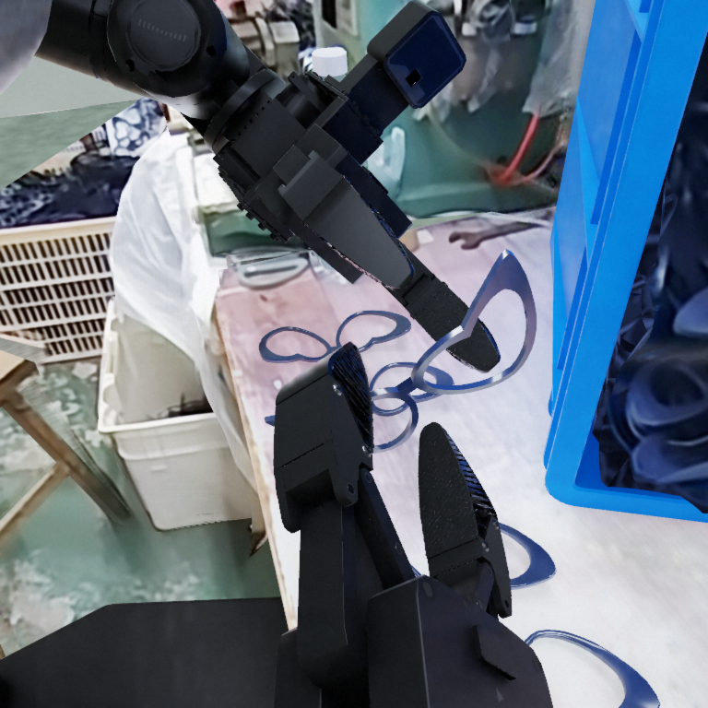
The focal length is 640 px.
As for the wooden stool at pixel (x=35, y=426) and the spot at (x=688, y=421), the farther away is the wooden stool at pixel (x=35, y=426).
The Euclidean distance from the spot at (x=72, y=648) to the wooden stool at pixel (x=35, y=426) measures 37.7 cm.
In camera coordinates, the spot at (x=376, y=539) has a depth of 21.1 cm.
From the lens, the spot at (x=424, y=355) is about 26.9 cm away.
